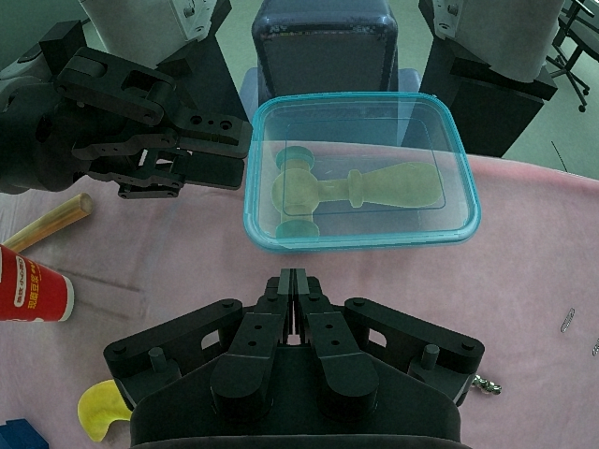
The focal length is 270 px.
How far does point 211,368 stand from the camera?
67 millimetres

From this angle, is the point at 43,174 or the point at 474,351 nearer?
the point at 474,351

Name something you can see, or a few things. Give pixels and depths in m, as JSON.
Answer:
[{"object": "wooden stick", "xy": [16, 244], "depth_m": 0.223}]

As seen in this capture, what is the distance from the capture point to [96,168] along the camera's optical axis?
13.6 cm

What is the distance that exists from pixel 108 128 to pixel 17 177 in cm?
7.8

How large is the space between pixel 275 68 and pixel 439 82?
0.248 m

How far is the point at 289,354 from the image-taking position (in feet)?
0.245

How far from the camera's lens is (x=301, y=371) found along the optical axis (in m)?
0.067

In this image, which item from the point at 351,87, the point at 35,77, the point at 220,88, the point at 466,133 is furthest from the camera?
the point at 220,88

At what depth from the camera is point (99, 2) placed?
17.7 cm

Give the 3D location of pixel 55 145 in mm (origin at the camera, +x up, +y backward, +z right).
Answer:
(48, -112, -148)

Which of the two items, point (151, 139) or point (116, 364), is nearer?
point (116, 364)

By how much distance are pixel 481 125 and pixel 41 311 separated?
580 millimetres

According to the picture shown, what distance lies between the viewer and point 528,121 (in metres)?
0.274

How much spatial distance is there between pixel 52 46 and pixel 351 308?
0.249 m

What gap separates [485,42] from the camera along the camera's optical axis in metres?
0.212

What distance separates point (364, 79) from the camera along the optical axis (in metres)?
0.362

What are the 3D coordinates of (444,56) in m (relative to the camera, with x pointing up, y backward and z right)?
(0.215, -0.265, 0.185)
